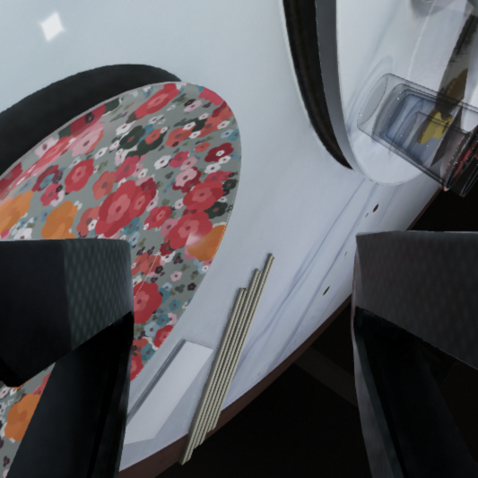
What would you say the width of the clear glass at (445, 137) is? I need it in mm. 47 mm
Which of the white square slab or the clear glass at (445, 137) is the shorter distance from the camera? the clear glass
